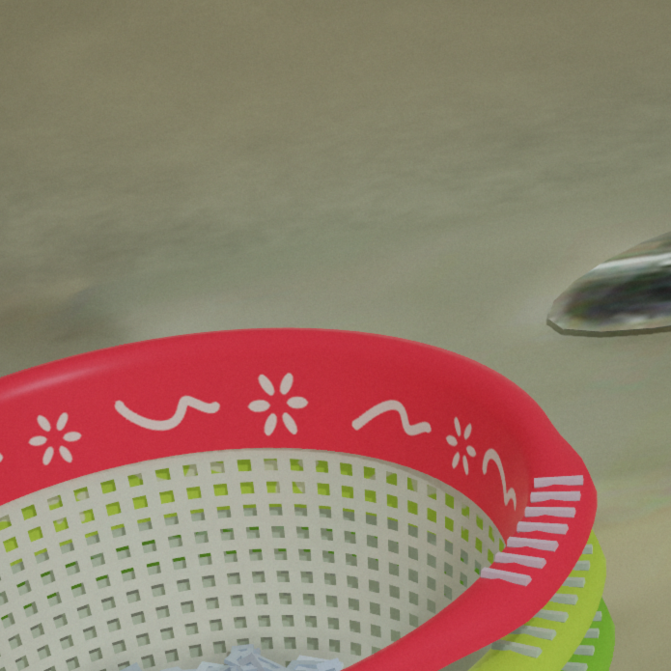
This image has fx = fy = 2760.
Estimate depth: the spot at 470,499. The distance between the camera and the spot at 470,499 comes out to 52.9cm.
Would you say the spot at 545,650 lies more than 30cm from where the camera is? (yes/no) Yes.
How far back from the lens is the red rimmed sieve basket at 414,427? From the viewpoint of this photo, the red rimmed sieve basket at 414,427 is 54.3cm away.
